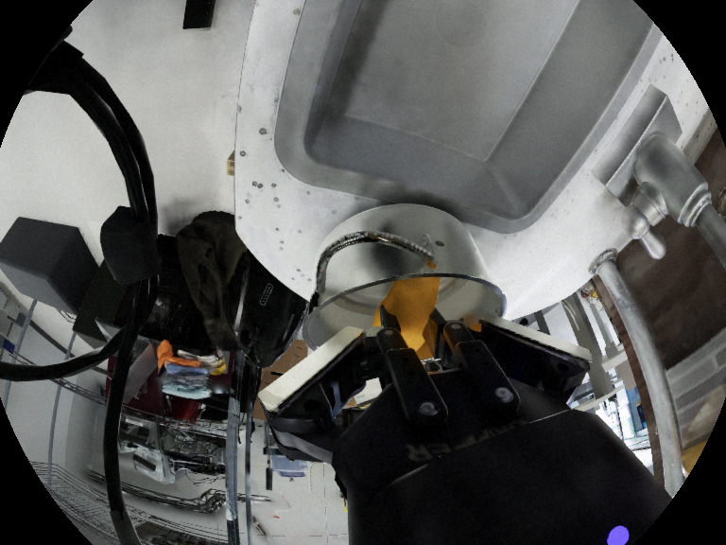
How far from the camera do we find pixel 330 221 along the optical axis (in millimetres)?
165

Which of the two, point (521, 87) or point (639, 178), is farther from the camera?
point (521, 87)

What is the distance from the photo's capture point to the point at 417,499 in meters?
0.032

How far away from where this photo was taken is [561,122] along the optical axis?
0.411 feet

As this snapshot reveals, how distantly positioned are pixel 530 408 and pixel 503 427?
1.4 centimetres

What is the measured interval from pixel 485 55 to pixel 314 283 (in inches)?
7.80

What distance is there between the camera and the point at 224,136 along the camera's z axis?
60.5cm

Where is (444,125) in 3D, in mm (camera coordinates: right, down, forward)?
(63, -114, 176)

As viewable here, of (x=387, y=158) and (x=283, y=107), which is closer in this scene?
(x=283, y=107)

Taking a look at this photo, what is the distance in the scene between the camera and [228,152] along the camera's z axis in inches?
25.50

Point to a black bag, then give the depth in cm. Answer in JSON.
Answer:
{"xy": [208, 237], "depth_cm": 73.7}

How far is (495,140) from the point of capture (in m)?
0.184

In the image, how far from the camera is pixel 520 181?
0.168 meters

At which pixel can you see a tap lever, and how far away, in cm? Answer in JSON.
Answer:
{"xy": [632, 224], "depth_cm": 11.0}

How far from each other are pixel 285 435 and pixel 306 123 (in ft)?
0.431

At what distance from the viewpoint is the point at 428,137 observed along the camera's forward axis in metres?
0.185

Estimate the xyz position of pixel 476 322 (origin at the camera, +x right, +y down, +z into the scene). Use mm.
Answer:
(85, 37, 183)

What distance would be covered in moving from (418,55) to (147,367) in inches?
43.35

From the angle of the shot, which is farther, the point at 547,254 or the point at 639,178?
the point at 547,254
